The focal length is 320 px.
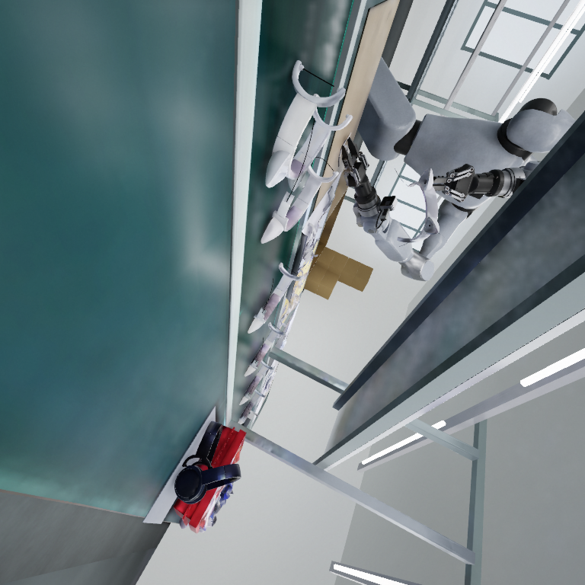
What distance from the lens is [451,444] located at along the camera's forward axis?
4.368ft

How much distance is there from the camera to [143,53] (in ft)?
0.611

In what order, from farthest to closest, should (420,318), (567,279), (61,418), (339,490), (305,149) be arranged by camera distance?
(339,490) > (420,318) > (305,149) > (567,279) > (61,418)

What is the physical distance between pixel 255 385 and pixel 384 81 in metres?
1.306

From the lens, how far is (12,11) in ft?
0.410

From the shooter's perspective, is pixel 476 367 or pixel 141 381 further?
pixel 476 367

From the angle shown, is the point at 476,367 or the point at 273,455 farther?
the point at 273,455

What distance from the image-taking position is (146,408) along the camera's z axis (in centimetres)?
42.3

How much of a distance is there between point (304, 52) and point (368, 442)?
871 millimetres

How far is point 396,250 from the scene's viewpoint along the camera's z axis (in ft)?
3.715

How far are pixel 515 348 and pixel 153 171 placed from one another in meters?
0.473

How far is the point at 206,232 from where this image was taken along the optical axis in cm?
36.1

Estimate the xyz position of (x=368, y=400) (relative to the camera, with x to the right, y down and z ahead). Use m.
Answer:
(0.255, 0.363, 1.062)

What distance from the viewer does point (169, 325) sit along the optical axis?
0.377 meters

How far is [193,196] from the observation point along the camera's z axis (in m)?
0.302

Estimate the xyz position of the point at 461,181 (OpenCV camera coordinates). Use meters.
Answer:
(0.436, -0.285, 0.812)

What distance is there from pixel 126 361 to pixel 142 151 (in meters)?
0.208
